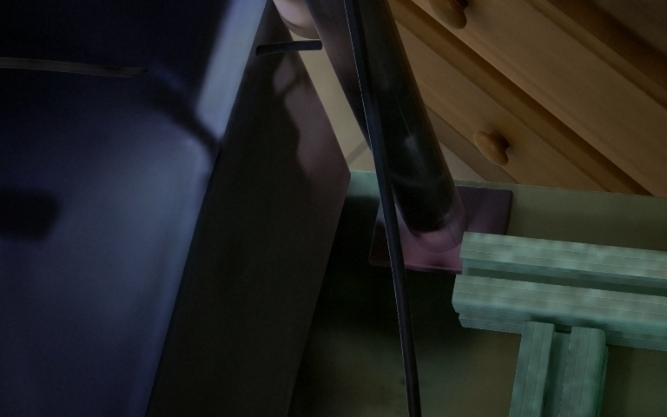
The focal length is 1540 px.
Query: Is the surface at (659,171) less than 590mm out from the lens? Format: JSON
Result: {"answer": false}
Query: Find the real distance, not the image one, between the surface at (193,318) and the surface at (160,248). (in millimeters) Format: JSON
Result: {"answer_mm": 33}
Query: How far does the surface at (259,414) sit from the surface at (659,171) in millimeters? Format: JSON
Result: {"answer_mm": 521}
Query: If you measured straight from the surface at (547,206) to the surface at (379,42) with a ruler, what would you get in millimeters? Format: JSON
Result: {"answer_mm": 218}
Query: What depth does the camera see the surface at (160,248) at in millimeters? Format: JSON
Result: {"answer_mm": 627}
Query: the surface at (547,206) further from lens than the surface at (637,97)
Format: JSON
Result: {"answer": false}
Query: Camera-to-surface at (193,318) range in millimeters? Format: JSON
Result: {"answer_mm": 636}
